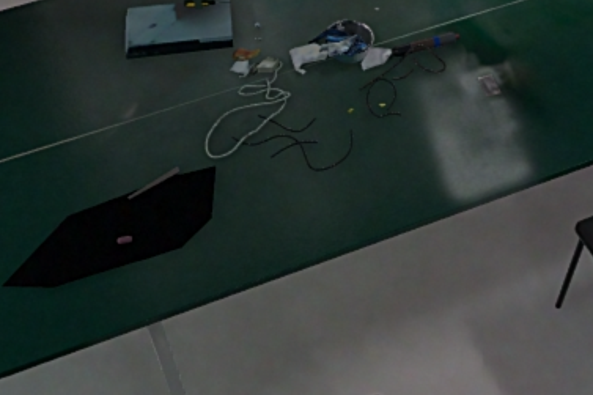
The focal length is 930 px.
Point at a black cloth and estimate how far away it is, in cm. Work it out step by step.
Location: (172, 216)
Edges: (25, 260), (213, 200)
Size in the image = √((213 - 25)² + (260 - 200)²) = 197 px
Real size ≈ 49.1 cm
Distance = focal length · real size / size in the image = 930 · 49.1 / 197 = 231.8 cm
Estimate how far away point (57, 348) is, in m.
2.189
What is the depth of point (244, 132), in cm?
256.9
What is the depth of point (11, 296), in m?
2.271
